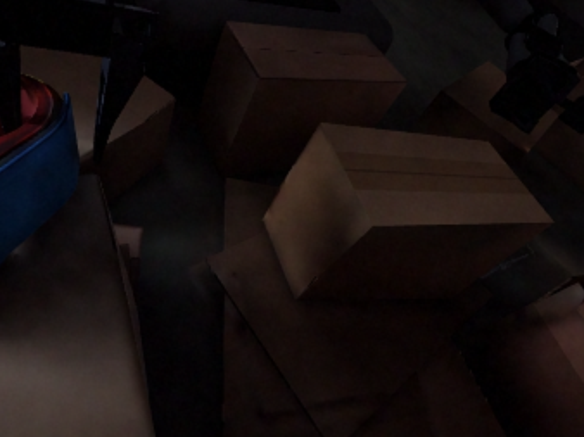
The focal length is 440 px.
Estimate the camera's range to the closed cardboard box at (332,71).
Answer:
60.8 cm
The cardboard box at (360,246): how long?
Answer:
32.9 cm
